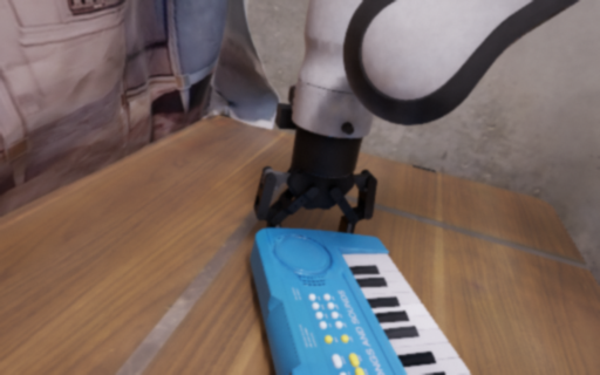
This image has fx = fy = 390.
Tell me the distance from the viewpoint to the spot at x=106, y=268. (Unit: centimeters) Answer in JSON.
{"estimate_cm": 42}

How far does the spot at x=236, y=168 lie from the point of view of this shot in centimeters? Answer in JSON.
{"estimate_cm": 68}

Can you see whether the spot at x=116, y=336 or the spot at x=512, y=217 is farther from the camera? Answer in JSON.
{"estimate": "spot at x=512, y=217"}

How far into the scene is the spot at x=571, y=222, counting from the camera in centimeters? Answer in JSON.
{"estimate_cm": 78}

